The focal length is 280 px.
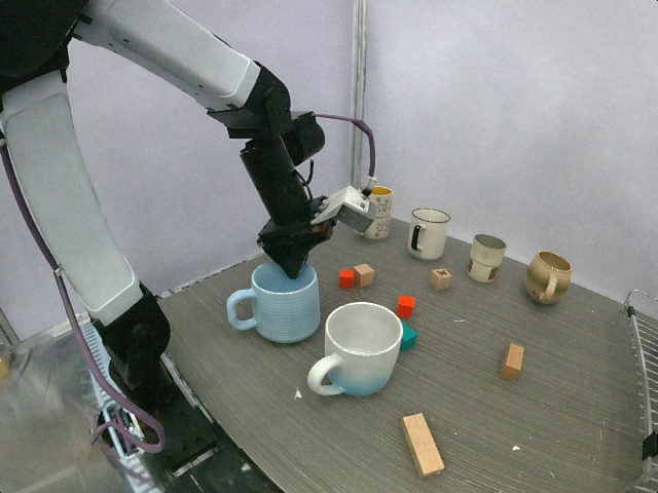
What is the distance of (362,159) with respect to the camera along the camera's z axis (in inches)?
35.23

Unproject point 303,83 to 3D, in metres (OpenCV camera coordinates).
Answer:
(-0.066, -0.428, 0.656)

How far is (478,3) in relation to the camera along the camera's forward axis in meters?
0.457

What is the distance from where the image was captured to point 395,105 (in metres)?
0.745

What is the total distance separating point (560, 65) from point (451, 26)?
0.299 m

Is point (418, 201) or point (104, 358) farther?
point (418, 201)

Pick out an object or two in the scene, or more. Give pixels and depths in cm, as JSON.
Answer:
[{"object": "light blue cup", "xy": [285, 319], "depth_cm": 36.2}, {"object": "tan cup", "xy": [554, 283], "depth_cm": 39.2}, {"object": "long wooden block", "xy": [425, 459], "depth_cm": 22.0}, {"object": "tan wooden block", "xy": [365, 272], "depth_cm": 51.5}, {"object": "metal dish rack", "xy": [631, 311], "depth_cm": 30.0}, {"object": "white cup", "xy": [429, 222], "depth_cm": 57.0}]

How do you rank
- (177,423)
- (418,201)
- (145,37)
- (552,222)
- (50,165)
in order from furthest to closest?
1. (418,201)
2. (552,222)
3. (177,423)
4. (145,37)
5. (50,165)

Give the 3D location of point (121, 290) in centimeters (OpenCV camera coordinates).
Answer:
(-17.0, 3.6, 18.7)

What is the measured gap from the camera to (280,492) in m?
0.200

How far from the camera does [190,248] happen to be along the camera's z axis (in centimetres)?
58.1

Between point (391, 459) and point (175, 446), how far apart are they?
0.739 feet

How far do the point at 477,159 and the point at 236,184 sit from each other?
0.608 meters

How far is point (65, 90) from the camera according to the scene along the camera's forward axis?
4.25 inches

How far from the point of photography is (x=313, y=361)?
366 millimetres

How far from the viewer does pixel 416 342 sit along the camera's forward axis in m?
0.396

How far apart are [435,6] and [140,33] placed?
0.763 m
